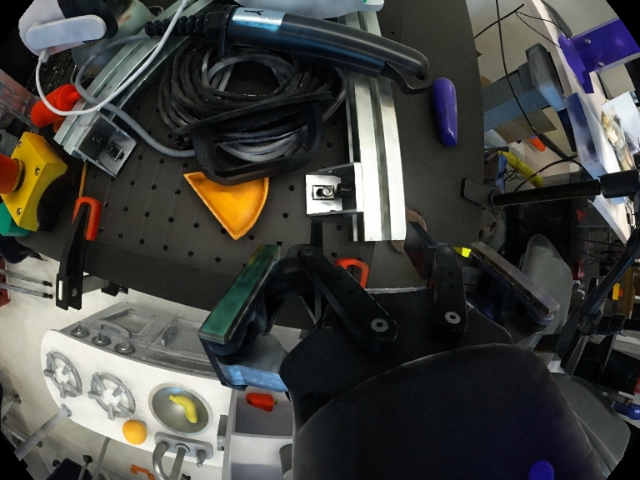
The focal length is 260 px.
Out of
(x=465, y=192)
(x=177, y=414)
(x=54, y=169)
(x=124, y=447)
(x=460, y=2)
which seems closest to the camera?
(x=54, y=169)

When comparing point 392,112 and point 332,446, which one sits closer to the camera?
point 332,446

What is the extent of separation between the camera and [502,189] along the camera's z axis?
714 mm

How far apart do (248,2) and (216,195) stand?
183 millimetres

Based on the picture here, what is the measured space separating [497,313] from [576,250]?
1.340m

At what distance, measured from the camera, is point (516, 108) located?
42.1 centimetres

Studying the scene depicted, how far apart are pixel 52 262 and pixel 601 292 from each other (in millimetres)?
1623

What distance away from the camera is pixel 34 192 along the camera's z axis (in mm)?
130

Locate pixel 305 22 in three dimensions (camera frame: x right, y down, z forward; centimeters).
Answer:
(-1.2, -17.5, 15.4)

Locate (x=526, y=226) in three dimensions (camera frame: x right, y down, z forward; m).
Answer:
(1.087, -0.072, 1.050)

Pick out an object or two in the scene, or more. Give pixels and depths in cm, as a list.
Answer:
- emergency stop button (37,198): 13.6 cm
- purple eggplant (447,91): 25.6 cm
- clamp (80,285): 16.8 cm

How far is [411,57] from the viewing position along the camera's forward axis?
0.169 metres

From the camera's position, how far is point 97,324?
49.3 centimetres

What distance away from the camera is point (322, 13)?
0.168 meters

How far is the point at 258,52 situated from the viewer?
208mm

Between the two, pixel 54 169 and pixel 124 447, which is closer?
pixel 54 169

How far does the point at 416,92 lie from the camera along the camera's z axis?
0.591 ft

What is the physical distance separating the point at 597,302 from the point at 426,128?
31.5 cm
